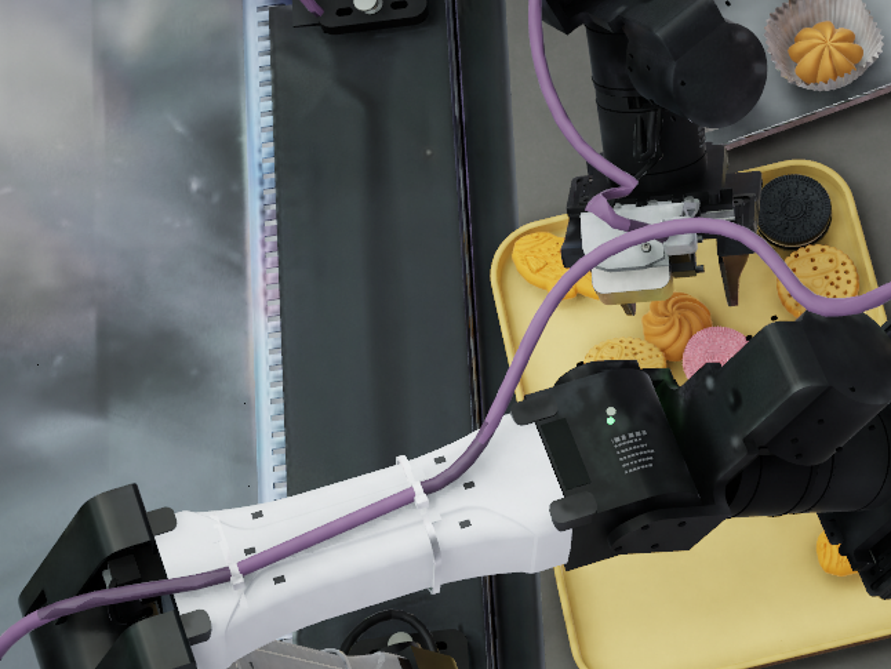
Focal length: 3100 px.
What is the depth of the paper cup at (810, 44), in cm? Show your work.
True size ≈ 6.6 cm
Edge pixels: (775, 65), (870, 11)
Size in the image = √((870 - 775)² + (65 - 11)²) = 109 px
Depth = focal length × true size / size in the image = 3100 × 6.6 / 109 = 187.7 cm
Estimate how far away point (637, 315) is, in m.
1.856
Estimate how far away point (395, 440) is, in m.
1.849
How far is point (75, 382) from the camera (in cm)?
189.7
